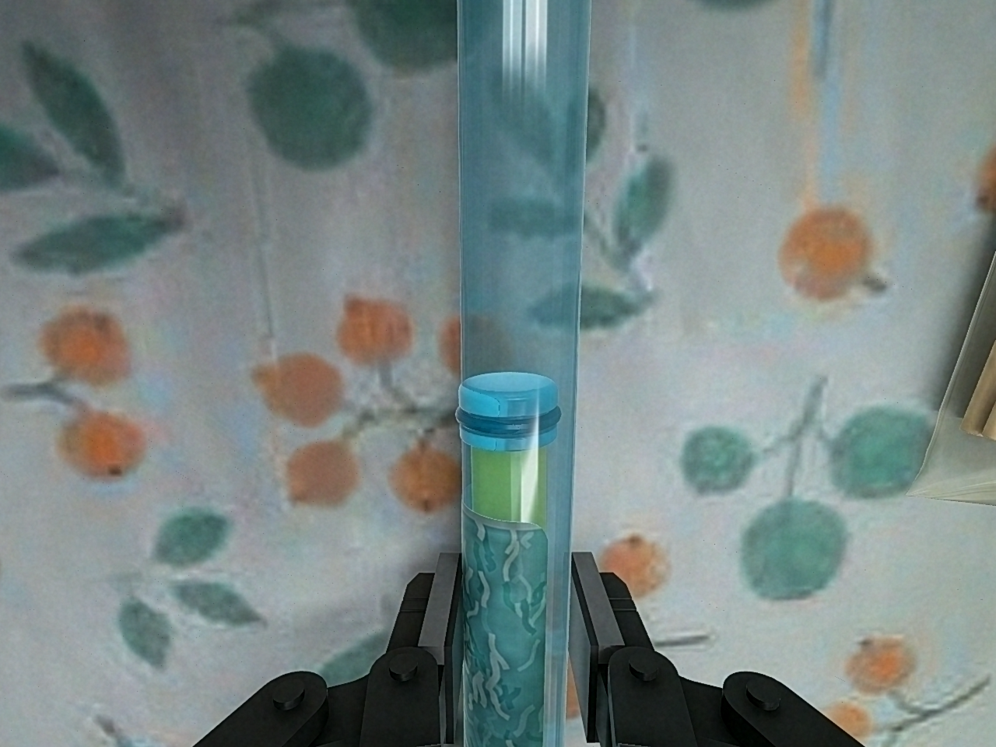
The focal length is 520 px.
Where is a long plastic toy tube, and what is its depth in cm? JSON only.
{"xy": [506, 476], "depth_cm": 10.8}
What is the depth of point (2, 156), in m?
0.138
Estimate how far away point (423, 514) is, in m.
0.158
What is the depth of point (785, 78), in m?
0.135
